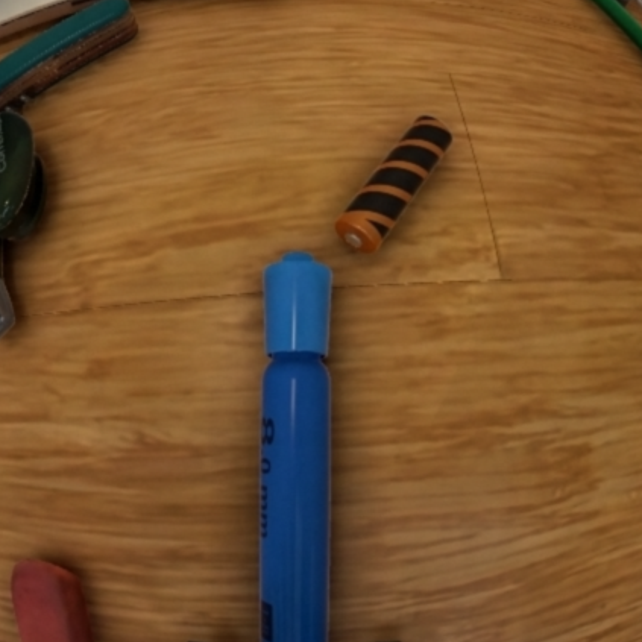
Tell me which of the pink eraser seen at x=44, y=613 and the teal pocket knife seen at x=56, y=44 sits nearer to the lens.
the pink eraser
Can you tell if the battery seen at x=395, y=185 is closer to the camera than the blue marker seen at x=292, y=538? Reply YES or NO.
NO
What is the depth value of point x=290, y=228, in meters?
0.136 m
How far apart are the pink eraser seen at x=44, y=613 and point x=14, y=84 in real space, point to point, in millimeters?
190 mm
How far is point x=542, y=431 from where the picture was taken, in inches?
4.8 in
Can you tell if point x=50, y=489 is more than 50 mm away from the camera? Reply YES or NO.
YES
